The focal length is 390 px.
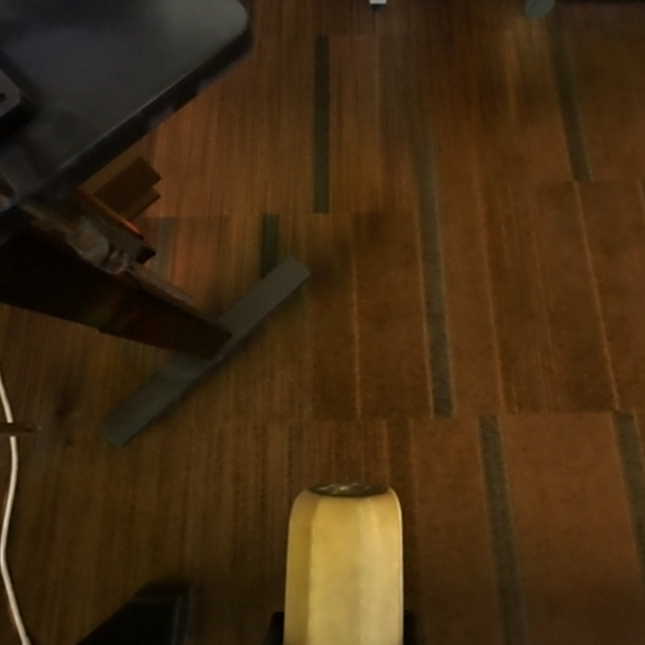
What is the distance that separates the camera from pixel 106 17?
0.955 feet

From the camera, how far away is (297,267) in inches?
36.46

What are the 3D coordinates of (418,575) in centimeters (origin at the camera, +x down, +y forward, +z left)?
(55.1, 84.6, -21.5)

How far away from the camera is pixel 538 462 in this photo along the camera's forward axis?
85.8 centimetres

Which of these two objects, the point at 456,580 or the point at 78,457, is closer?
the point at 456,580

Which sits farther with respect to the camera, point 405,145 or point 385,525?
point 405,145

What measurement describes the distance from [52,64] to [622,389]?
44.60 inches

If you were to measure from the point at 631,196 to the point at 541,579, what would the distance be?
3.215ft

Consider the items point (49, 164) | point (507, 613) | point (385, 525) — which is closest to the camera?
point (385, 525)

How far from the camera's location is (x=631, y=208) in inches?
37.41

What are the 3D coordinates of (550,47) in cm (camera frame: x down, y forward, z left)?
(-83.4, 107.6, -69.6)

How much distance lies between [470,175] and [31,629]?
1.480 meters

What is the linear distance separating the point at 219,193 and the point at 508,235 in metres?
0.795

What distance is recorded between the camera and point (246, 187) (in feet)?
3.574

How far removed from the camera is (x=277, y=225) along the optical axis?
1055mm

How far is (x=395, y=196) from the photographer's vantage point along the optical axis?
3.394 ft

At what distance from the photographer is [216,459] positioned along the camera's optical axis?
3.115ft
